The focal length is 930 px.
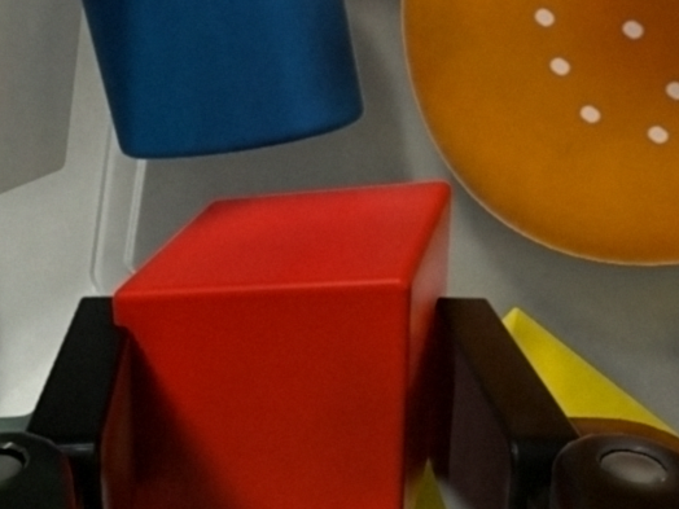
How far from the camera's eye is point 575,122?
0.129 metres

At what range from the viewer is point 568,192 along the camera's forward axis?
13.4cm

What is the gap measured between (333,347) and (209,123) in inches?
1.87

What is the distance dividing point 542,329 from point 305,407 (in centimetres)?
6.6

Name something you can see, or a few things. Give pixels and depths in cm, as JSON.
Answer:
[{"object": "toy bun", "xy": [608, 82], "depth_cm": 12.6}, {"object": "red block", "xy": [312, 455], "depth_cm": 10.5}, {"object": "blue block", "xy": [244, 14], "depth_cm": 12.6}]

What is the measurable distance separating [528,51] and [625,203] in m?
0.025

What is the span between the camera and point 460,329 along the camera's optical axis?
0.109 metres

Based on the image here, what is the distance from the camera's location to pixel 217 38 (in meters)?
0.127

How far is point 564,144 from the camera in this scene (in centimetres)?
13.1

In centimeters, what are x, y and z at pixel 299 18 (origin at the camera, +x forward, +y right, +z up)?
(12.8, -0.6, 3.3)

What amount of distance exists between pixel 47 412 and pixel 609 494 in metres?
0.049

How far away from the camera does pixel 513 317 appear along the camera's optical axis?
0.155m

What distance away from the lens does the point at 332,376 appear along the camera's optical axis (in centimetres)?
10.0

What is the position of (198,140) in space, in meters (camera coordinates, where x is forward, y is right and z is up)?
(0.134, -0.021, 0.017)

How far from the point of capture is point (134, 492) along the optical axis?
0.110 metres
